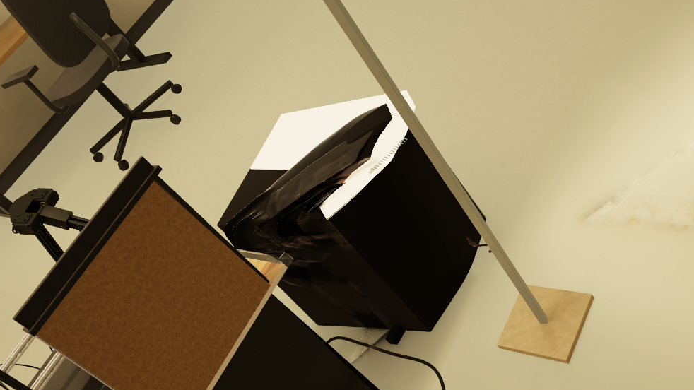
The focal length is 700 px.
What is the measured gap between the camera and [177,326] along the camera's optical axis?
129.9 centimetres

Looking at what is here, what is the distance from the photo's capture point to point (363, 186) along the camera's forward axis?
1597mm

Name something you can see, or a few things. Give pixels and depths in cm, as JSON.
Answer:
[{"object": "black jacket", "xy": [285, 229], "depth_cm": 165.4}]

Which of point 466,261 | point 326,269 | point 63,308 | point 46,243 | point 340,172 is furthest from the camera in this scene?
point 466,261

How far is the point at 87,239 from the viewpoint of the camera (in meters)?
1.164

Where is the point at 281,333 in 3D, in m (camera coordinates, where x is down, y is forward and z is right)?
(0.296, 1.485, -0.139)

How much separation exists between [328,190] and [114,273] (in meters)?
0.584

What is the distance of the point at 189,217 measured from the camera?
51.50 inches

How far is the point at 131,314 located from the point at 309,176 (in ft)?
1.920

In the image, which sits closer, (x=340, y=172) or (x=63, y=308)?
(x=63, y=308)

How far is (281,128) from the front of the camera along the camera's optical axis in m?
1.985

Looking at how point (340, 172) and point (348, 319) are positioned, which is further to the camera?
point (348, 319)

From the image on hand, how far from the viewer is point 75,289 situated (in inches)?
45.40

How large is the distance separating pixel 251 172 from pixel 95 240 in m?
0.775

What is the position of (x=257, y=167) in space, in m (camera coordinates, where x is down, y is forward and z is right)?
(-0.077, 1.915, -0.245)

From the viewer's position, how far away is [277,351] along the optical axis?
147.8 centimetres

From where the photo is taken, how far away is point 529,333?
167.6cm

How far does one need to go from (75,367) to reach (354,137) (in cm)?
92.5
